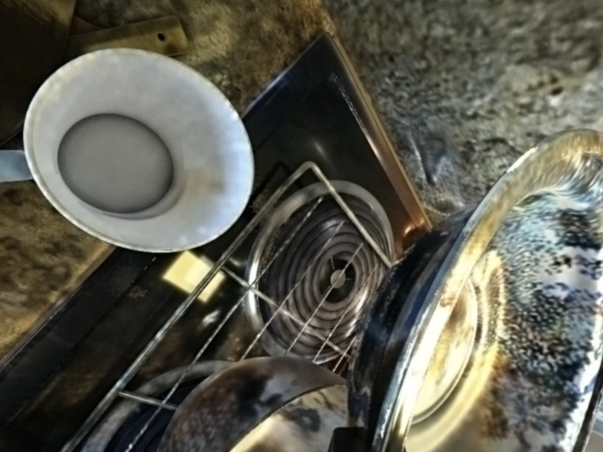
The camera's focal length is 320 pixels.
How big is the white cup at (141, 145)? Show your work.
Actual size ≈ 8.7 cm
Edges: (96, 237), (183, 63)
Size in pixels = sqrt((183 - 96)^2 + (237 - 63)^2) = 195 px
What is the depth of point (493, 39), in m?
0.26
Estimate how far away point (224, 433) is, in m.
0.20
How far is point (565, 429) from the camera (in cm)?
22.2
